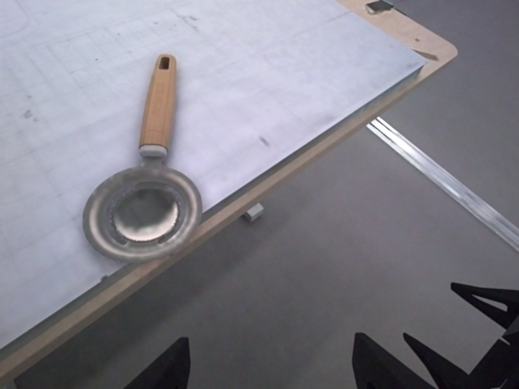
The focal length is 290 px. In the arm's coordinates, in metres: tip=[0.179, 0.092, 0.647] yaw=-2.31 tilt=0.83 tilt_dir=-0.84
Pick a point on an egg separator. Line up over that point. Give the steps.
Egg separator: at (141, 233)
Spot straight below the gripper: (230, 363)
Error right in the picture ≈ -0.075 m
Error up in the picture ≈ 0.068 m
Picture right, in the arm's axes = (cos(yaw), sin(yaw)) = (cos(-2.31), sin(-2.31)) = (-0.674, -0.739)
Picture up, in the arm's axes = (-sin(yaw), cos(yaw)) = (0.739, -0.674)
Move = error right × picture right + error up × picture up = -0.075 × (-0.674, -0.739) + 0.068 × (0.739, -0.674) = (0.101, 0.010) m
New position = tip + move = (0.179, 0.092) + (0.101, 0.010) = (0.280, 0.102) m
Length of the move = √(0.101² + 0.010²) = 0.101 m
Lined up already (within 0.02 m)? 0.101 ≥ 0.02, so no
